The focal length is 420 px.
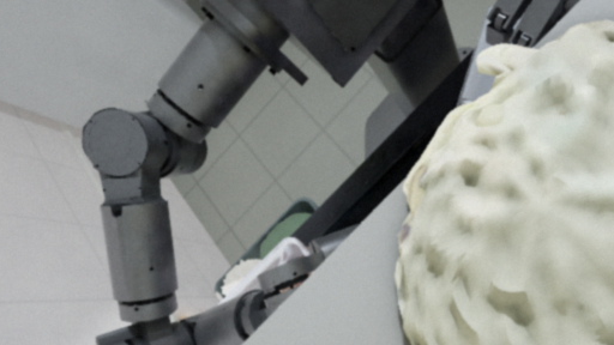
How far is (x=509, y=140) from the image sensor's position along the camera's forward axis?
0.22 m

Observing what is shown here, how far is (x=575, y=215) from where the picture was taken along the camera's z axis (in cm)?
18.7

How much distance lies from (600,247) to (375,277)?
0.423ft

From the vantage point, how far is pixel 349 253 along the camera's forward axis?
10.71 inches

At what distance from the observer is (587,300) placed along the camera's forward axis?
0.18m

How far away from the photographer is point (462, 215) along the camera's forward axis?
0.718ft

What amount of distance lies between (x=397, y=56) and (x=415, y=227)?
56.2cm

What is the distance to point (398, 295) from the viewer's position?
24.2 cm

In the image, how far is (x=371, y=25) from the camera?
0.62m

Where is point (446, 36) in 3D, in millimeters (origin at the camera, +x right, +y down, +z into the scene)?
(271, -248, 792)

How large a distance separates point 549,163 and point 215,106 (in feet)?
1.58

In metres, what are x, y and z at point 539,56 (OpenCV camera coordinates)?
(0.131, -0.063, 0.225)

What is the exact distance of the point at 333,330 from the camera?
0.866 ft

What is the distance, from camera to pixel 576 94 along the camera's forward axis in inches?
8.02

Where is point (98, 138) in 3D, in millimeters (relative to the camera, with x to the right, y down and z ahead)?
(-241, -34, 572)
